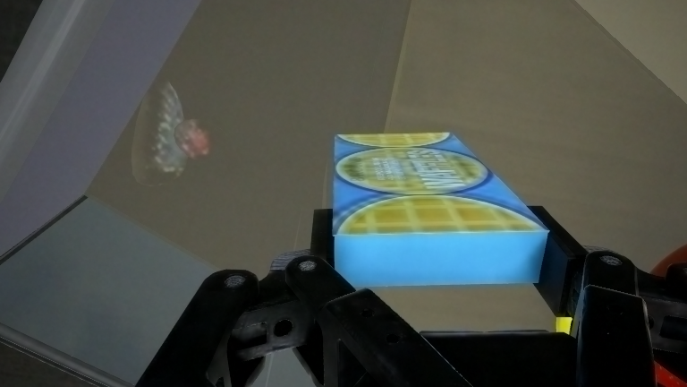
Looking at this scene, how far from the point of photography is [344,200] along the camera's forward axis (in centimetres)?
16.4

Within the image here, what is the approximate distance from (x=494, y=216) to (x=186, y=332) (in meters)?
0.102

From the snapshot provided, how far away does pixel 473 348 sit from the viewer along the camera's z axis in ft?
0.302

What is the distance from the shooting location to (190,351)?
0.089 meters

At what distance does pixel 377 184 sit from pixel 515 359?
9.9 cm

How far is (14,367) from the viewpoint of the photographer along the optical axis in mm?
1613

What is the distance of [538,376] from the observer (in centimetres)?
8.4

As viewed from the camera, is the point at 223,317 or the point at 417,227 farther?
the point at 417,227

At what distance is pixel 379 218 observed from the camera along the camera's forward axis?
149 mm

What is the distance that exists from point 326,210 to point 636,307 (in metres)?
0.094

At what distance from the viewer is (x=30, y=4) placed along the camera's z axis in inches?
46.77

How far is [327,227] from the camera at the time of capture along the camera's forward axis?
0.475 ft

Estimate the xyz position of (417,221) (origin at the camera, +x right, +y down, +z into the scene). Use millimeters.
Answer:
(24, 9, 146)

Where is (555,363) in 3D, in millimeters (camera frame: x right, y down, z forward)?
(41, 33, 88)

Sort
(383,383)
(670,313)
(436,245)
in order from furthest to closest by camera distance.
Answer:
(436,245), (670,313), (383,383)

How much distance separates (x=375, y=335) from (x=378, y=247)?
0.056 meters

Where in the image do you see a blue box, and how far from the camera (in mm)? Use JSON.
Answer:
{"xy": [415, 192], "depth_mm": 170}

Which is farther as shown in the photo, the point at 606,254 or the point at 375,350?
the point at 606,254
